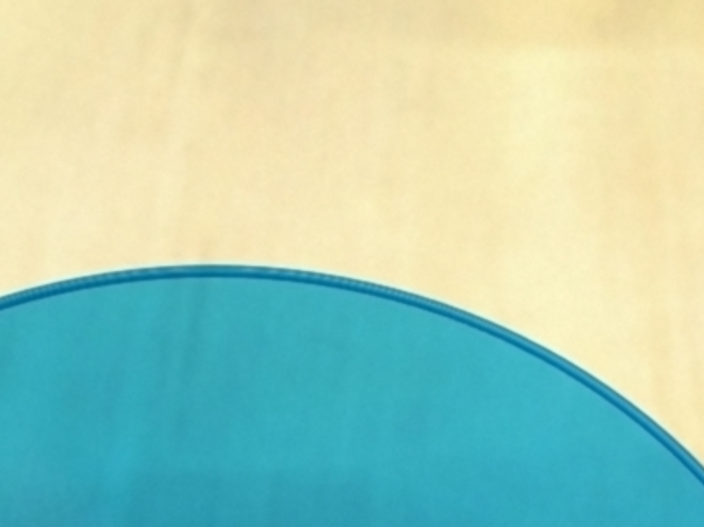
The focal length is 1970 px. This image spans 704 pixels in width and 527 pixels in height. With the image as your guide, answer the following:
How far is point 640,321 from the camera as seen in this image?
0.934 feet

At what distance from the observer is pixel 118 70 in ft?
1.012

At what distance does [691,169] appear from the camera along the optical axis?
306mm

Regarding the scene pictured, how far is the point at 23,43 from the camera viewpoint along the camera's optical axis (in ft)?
1.018

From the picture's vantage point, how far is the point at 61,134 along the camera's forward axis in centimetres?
29.8

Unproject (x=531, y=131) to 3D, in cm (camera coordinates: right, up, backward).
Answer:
(2.8, 2.1, -30.8)

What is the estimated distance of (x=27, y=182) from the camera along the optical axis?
0.956 ft

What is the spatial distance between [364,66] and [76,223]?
0.056m

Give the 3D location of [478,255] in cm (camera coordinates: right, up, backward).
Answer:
(1.9, 0.1, -29.0)

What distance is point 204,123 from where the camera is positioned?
30.3cm

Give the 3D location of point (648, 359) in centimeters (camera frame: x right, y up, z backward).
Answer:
(4.2, -1.4, -28.0)

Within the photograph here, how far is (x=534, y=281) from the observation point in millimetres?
288

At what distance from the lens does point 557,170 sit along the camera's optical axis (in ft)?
0.994
